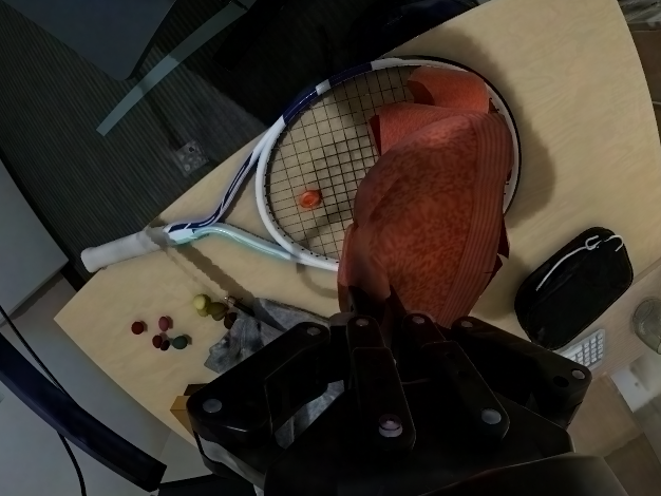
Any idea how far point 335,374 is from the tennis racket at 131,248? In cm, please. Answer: approx. 45.5cm
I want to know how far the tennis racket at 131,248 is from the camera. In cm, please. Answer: approx. 45.4cm
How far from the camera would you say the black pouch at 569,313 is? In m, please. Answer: approx. 0.444m
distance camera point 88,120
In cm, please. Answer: approx. 107.9cm
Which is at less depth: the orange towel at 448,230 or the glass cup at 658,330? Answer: the orange towel
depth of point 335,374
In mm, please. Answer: approx. 119mm
